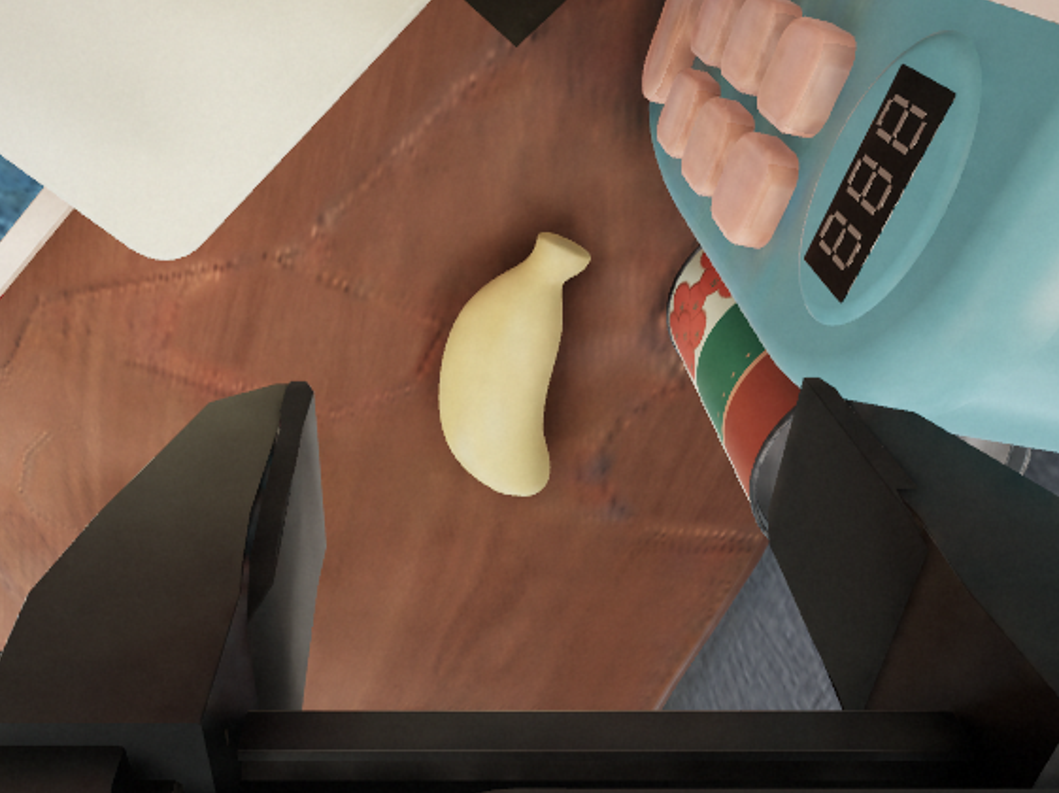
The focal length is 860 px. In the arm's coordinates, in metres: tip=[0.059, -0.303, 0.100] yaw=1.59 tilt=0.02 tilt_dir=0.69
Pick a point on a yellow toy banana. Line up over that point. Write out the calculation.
Yellow toy banana: pixel (503, 440)
Spot straight below the gripper: (471, 76)
Error right in the picture ≈ 0.011 m
Error up in the picture ≈ -0.105 m
Picture right, in the arm's axes = (cos(yaw), sin(yaw)) = (cos(1.59), sin(1.59)) = (-0.019, 1.000)
Picture up, in the arm's axes = (-sin(yaw), cos(yaw)) = (-1.000, -0.019)
Move = error right * picture right + error up * picture up = 0.011 * (-0.019, 1.000) + (-0.105) * (-1.000, -0.019) = (0.105, 0.013) m
Goal = tip + move = (0.059, -0.303) + (0.105, 0.013) = (0.164, -0.290) m
Length of the move = sqrt(0.105^2 + 0.013^2) = 0.106 m
Lined up already (within 0.02 m)? 0.106 >= 0.02, so no
